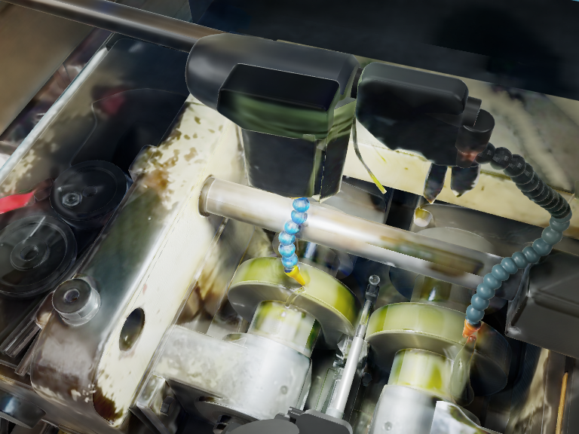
Operator: Please tell me the depth of the point at (59, 275) as seen from the camera.
Robot: 0.581 metres
Operator: Please tell me the depth of the black disc at (77, 189) as seen from the camera.
Robot: 0.637 metres
Operator: Please tell me the depth of the point at (514, 420) as seen from the camera.
Robot: 0.620 metres
Operator: Please tell me the depth of the point at (444, 227) as seen from the camera.
Robot: 0.670 metres
Operator: Please tell me the depth of the point at (500, 416) as seen from the camera.
Robot: 0.654 metres
Operator: Please tell me the depth of the segmented coolant hose at (516, 162) as seen from the camera.
Robot: 0.384 metres
Operator: Please tell me the depth of the point at (381, 312) as seen from the camera.
Robot: 0.625 metres
Operator: is the point at (354, 316) further away than 0.35 metres from cam
Reply YES or NO.
Robot: YES
